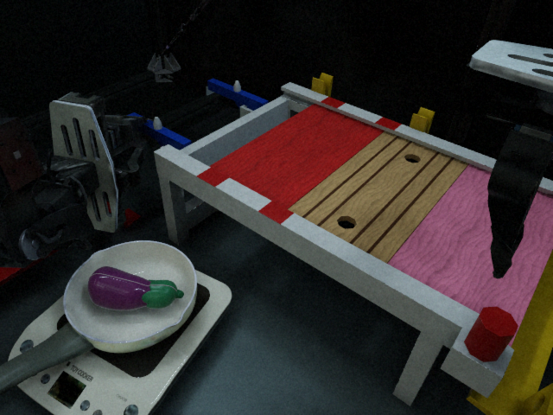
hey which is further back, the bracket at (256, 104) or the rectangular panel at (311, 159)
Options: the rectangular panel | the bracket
the bracket
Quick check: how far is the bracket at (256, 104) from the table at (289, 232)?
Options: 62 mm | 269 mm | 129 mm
269 mm
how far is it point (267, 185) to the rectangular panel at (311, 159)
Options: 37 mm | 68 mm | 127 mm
68 mm
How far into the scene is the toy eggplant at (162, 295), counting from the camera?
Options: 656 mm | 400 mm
400 mm
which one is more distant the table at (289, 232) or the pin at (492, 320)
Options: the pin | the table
the table
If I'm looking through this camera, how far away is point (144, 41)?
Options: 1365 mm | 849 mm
849 mm
